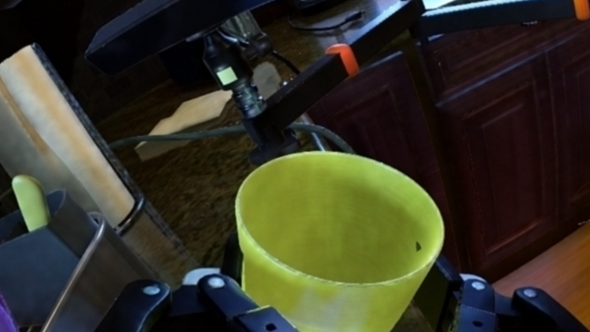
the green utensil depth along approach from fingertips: 6.0 centimeters
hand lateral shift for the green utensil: 17.0 centimeters left
